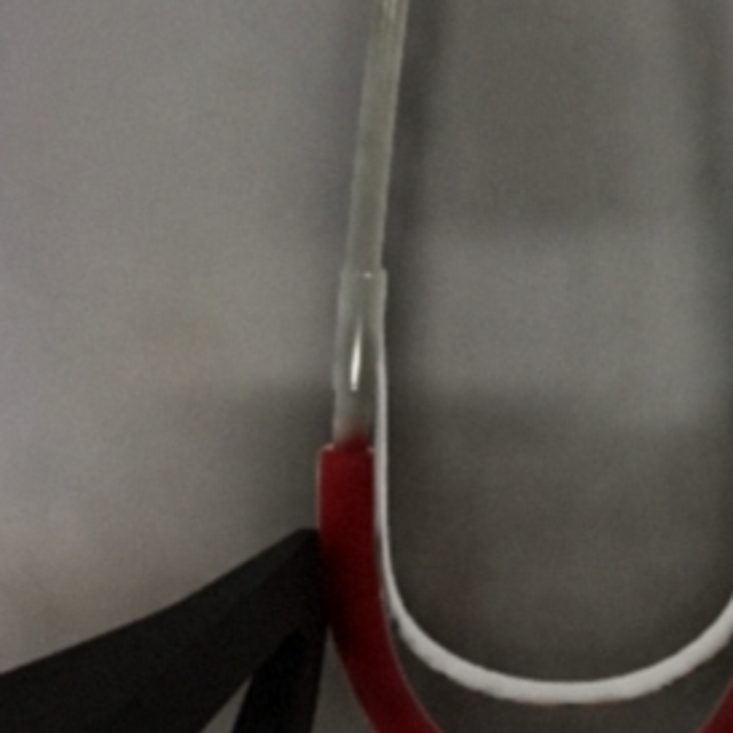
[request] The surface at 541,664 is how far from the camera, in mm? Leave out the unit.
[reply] 143
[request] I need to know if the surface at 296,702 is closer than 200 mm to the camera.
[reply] yes
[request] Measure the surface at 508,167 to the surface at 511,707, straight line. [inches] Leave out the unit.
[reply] 3.8
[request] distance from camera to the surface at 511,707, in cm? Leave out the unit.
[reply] 14.5
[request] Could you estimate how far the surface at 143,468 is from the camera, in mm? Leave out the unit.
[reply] 154
